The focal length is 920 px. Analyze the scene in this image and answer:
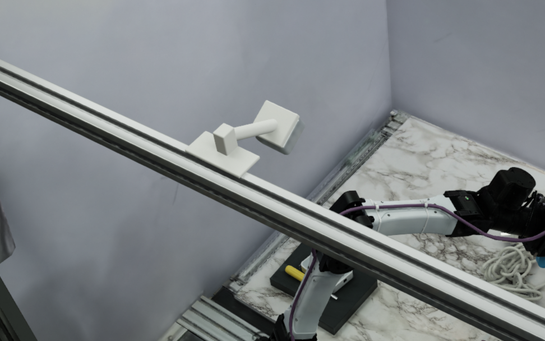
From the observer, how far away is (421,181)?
2.24 m

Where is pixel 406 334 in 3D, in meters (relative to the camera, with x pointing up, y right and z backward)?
(-0.346, 0.282, -1.938)

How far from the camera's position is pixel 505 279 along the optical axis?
200.4cm

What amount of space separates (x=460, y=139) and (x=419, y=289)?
1.55 m

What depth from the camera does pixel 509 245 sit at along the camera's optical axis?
2067 millimetres

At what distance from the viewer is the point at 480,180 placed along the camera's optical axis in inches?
87.26

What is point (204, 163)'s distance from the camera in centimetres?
94.8

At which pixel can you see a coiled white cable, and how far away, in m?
(512, 257), 2.011 m

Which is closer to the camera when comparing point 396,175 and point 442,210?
point 442,210

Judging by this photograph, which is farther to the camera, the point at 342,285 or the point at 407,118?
the point at 407,118

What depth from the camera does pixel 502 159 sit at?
225.6cm

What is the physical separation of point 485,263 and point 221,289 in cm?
59.1

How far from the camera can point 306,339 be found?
5.908ft

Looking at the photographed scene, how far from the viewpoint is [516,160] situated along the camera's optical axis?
224.9 centimetres

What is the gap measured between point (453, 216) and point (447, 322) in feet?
1.26

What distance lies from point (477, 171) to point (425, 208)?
0.62 m

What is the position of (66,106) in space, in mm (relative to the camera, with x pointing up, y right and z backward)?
(71, -231, -1031)

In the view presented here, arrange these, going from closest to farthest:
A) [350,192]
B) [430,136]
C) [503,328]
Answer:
[503,328], [350,192], [430,136]
